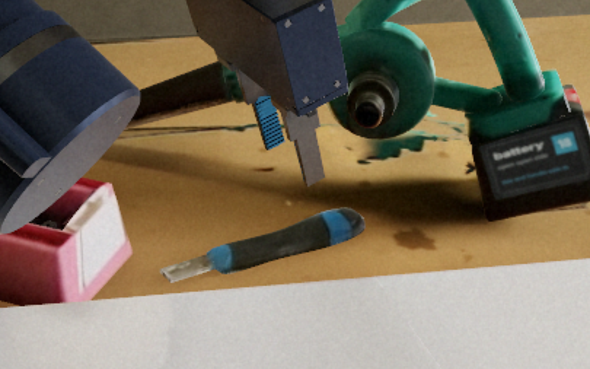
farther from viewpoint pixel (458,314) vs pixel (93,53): pixel (458,314)
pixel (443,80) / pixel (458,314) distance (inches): 9.4
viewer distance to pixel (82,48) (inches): 12.1
